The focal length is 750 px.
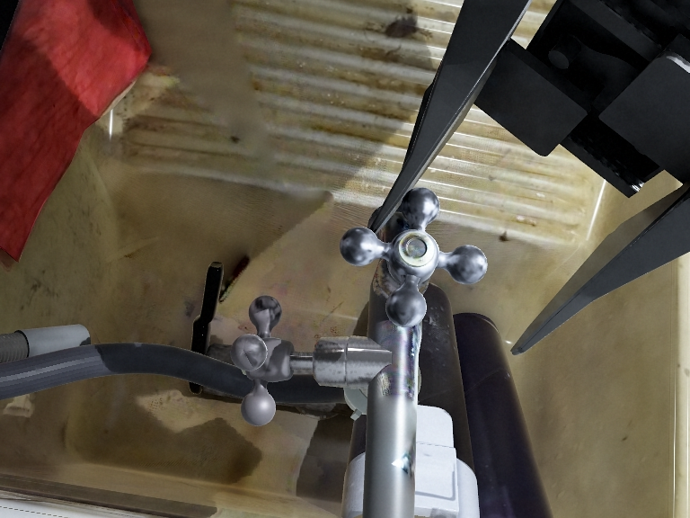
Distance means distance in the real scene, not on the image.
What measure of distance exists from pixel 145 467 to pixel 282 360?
19.66 inches

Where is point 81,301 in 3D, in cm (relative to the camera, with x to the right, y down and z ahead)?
(-26.0, 4.2, 73.8)

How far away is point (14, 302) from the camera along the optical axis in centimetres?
61.1

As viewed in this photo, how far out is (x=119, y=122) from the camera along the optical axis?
2.403 ft

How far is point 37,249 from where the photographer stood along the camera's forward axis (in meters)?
0.637

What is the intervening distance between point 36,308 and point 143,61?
0.255 metres

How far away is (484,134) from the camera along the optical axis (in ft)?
2.464

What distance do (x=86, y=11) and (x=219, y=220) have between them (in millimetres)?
244

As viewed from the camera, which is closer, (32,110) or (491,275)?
(32,110)

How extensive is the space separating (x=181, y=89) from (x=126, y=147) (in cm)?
7.8

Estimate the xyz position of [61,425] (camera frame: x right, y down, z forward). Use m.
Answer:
(-0.275, 0.162, 0.727)

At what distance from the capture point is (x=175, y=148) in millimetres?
739

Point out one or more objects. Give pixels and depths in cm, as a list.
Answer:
- valve handle (252, 349): 31.6 cm
- silver faucet tap (376, 376): 32.4 cm
- tap handle (401, 255): 29.3 cm
- dark gray hose (92, 365): 39.8 cm

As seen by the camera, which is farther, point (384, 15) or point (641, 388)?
point (384, 15)

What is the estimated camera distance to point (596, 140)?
0.320m

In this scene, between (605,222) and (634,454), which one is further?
(605,222)

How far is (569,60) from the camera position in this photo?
0.921 feet

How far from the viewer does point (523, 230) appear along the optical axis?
0.761m
